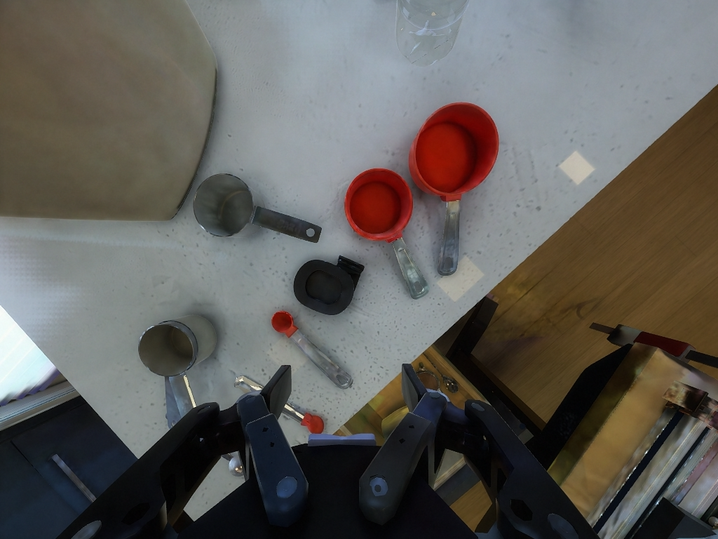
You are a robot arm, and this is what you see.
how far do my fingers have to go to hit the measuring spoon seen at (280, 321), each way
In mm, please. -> Shift 80 mm left, 16 mm up and 80 mm forward.
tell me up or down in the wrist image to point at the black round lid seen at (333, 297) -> In the picture, up.
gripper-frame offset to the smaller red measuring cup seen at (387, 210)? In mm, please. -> Using the gripper's own axes, the move from the fingertips to the smaller red measuring cup seen at (387, 210) is 38 mm right, 137 mm up and 73 mm forward.
